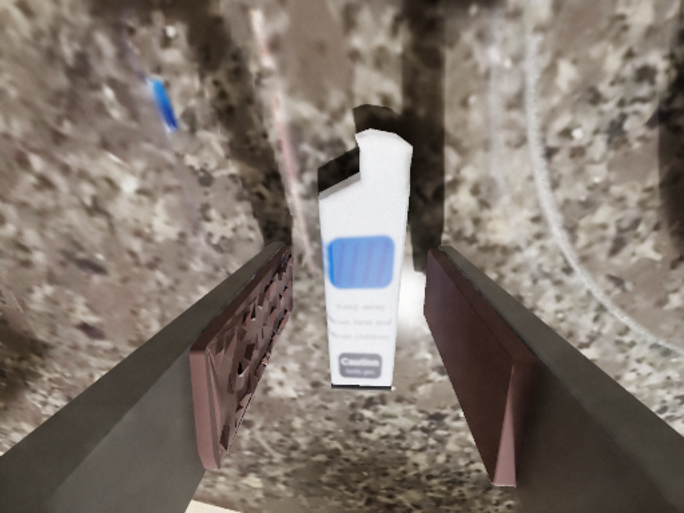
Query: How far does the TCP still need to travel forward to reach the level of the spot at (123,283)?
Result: Around 0.011 m to go.
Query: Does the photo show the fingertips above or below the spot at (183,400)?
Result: The fingertips appear above the spot at (183,400) in the photo.
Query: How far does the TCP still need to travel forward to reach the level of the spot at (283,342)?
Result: Around 0.015 m to go.
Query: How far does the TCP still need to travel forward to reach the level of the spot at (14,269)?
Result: Around 0.010 m to go.
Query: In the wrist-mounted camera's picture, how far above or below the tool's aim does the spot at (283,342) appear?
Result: Target offset 0.029 m down.
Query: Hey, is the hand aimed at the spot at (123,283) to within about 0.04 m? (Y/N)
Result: N.
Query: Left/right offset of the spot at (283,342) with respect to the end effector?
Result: That's 0.026 m left.
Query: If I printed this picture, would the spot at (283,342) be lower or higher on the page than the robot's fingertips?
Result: The spot at (283,342) is lower in the picture.
